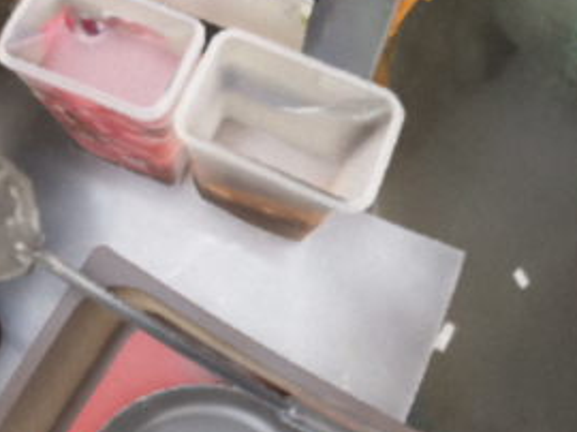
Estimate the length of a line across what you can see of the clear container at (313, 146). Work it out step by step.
True span ≈ 14.2 cm
Edges: (179, 100), (381, 181)
Span in the image = √((381 − 179)² + (181 − 100)²) = 218 px
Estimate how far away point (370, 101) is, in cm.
40.9
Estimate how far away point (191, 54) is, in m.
0.39
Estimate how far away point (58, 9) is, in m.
0.46
